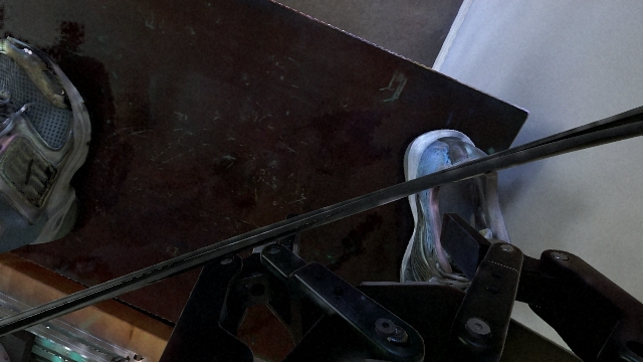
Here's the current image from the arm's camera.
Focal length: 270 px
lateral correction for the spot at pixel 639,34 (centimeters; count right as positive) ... 30.3
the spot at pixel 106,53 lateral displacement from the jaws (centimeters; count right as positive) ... -30.1
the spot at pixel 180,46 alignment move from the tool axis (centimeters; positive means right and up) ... (-20.2, 13.7)
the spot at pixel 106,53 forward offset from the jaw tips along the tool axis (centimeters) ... 21.9
